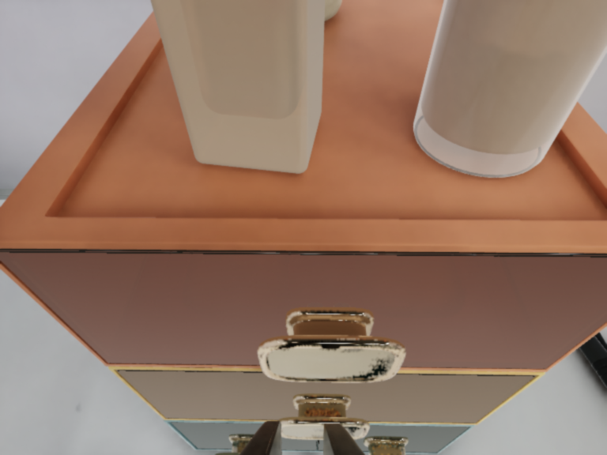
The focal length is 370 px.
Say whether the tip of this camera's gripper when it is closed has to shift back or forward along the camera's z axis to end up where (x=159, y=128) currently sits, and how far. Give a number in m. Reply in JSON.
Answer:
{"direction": "forward", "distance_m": 0.021}

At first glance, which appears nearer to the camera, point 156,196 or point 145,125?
point 156,196

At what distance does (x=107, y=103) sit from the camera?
0.122m

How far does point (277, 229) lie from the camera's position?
85mm

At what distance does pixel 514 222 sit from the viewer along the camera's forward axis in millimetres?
85

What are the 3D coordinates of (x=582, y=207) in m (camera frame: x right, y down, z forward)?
(0.070, -0.005, 0.093)

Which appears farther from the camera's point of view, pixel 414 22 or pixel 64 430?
pixel 64 430

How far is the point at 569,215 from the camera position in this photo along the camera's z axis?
91 mm

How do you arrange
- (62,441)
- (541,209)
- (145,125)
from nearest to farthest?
(541,209)
(145,125)
(62,441)

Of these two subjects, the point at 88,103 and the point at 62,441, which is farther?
the point at 62,441

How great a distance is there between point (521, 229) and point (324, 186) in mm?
48

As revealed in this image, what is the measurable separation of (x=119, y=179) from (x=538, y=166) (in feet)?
0.382

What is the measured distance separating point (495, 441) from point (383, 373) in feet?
0.690

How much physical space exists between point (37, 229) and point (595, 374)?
0.361 meters

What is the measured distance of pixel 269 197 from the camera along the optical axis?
0.096 metres

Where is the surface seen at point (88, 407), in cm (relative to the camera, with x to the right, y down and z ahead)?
(-15.6, 13.0, 26.8)

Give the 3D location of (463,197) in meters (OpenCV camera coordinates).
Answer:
(0.041, -0.008, 0.096)

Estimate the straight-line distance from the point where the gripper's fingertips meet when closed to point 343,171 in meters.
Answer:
0.067

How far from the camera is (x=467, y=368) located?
0.134 meters

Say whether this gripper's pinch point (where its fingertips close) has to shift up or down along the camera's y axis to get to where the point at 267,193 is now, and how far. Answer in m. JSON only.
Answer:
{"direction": "up", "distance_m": 0.058}

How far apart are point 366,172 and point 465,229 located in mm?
31

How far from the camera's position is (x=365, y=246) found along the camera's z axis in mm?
82

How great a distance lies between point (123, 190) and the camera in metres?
0.099

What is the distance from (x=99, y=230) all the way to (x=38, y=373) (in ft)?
0.910

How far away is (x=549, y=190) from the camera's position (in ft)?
0.319

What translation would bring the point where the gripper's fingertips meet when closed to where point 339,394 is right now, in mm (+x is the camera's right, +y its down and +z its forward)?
(16, 22, 61)

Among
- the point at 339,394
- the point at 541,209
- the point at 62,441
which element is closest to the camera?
the point at 541,209
